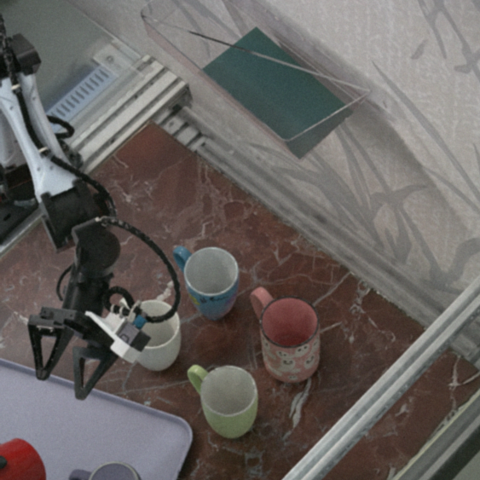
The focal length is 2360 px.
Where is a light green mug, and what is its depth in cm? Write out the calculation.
Position in the image: (220, 408)
Edge pixels: (216, 368), (244, 433)
Apparent size = √((244 - 216)² + (433 - 368)²) = 71 px
Physical size ≈ 10.7 cm
Depth = focal length · physical size / apparent size = 2360 · 10.7 / 71 = 355.7 cm
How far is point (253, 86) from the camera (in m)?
3.384
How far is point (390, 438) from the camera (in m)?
3.486
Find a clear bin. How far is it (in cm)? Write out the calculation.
Position in the image: (221, 23)
Edge pixels: (218, 95), (282, 19)
Apparent size = √((282 - 218)² + (95 - 19)²) = 99 px
Physical size ≈ 14.4 cm
Depth = focal length · physical size / apparent size = 2360 · 14.4 / 99 = 343.3 cm
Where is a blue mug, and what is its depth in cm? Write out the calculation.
Position in the image: (216, 284)
Edge pixels: (201, 249), (226, 313)
Apparent size = √((226 - 201)² + (313 - 249)²) = 69 px
Physical size ≈ 10.7 cm
Depth = focal length · physical size / apparent size = 2360 · 10.7 / 69 = 366.0 cm
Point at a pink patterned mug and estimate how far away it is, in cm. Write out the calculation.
Position in the image: (297, 347)
Edge pixels: (260, 338), (319, 325)
Apparent size = √((319 - 260)² + (338 - 325)²) = 60 px
Physical size ≈ 8.9 cm
Depth = focal length · physical size / apparent size = 2360 · 8.9 / 60 = 350.1 cm
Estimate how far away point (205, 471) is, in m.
3.462
